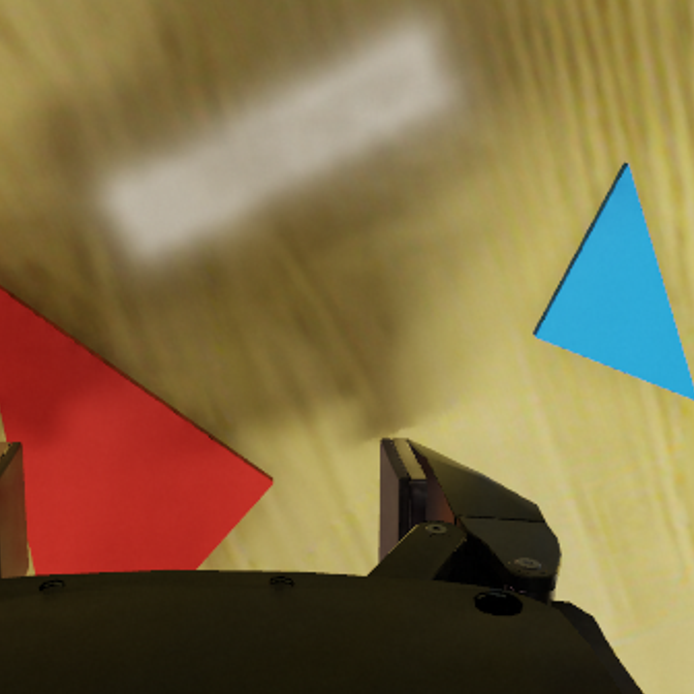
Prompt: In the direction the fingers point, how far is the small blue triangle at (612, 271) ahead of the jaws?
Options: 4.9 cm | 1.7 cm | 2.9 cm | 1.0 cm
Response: 2.9 cm

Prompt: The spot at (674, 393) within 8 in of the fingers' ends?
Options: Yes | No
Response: Yes

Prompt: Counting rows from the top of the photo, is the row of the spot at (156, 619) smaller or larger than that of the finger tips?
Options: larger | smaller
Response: larger

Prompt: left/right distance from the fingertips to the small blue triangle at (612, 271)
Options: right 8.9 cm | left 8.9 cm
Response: right 8.9 cm

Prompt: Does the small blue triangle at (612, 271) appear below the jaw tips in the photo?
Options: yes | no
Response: no

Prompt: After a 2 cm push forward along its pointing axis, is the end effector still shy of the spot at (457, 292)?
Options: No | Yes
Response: Yes

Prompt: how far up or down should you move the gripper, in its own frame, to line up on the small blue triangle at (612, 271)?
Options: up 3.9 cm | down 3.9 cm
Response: up 3.9 cm

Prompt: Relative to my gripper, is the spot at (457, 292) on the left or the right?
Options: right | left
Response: right

